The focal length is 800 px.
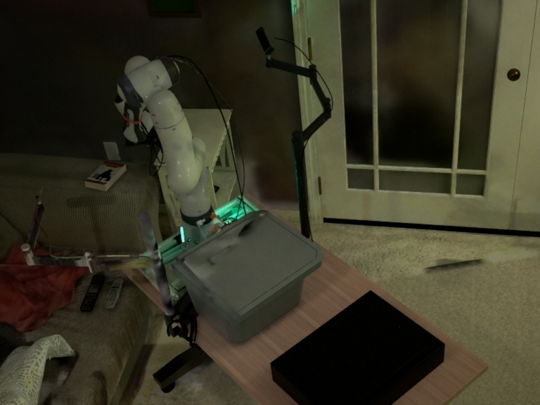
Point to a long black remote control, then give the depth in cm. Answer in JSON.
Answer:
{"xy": [99, 280], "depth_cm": 335.4}

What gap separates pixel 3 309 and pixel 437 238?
207.8cm

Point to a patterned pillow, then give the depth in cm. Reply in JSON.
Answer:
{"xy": [17, 373], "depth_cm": 283.1}

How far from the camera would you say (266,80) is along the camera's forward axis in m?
3.65

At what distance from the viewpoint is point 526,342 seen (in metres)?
3.44

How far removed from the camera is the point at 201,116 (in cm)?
367.1

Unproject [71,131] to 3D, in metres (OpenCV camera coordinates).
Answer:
(-1.027, -0.365, 4.090)

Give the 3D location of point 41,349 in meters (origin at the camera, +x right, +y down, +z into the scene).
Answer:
(-0.822, 0.529, 2.840)

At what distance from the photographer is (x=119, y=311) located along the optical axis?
3234 millimetres

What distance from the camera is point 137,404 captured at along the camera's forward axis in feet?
11.07

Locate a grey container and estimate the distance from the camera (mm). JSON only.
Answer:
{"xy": [228, 290], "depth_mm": 2552}

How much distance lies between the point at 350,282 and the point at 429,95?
1127mm

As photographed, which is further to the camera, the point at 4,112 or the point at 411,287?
the point at 4,112

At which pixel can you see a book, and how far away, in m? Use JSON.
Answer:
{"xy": [101, 181], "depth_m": 3.410}

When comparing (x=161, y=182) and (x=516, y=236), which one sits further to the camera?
(x=516, y=236)

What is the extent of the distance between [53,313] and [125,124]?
878 millimetres

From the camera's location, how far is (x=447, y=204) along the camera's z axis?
12.775 ft

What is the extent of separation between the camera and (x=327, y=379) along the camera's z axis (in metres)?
2.37

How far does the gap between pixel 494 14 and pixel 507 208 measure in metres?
1.02

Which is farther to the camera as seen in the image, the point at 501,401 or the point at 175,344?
the point at 175,344

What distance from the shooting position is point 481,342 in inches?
136.45
